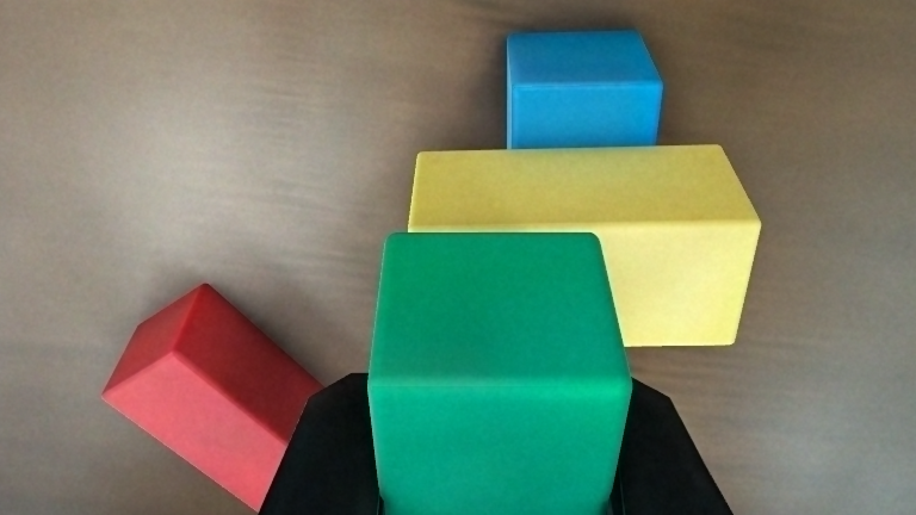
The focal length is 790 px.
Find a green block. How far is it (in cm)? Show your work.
Position in the image: (453, 364)
Edges: (368, 373), (629, 373)
Span in pixels = 629 − 368 = 261 px
Real span ≈ 2.9 cm
Distance = focal length × real span / span in pixels = 790 × 2.9 / 261 = 8.8 cm
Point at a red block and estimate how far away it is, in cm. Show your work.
Position in the image: (205, 343)
Edges: (174, 451), (261, 331)
Span in pixels = √((261 − 174)² + (451 − 331)²) = 148 px
Real span ≈ 4.0 cm
Distance = focal length × real span / span in pixels = 790 × 4.0 / 148 = 21.4 cm
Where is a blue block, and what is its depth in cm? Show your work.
Position in the image: (571, 67)
Edges: (507, 91), (662, 87)
Span in pixels = √((662 − 507)² + (91 − 87)²) = 155 px
Real span ≈ 3.0 cm
Distance = focal length × real span / span in pixels = 790 × 3.0 / 155 = 15.3 cm
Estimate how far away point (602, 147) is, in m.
0.159
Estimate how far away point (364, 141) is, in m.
0.193
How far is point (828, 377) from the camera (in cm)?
23.7
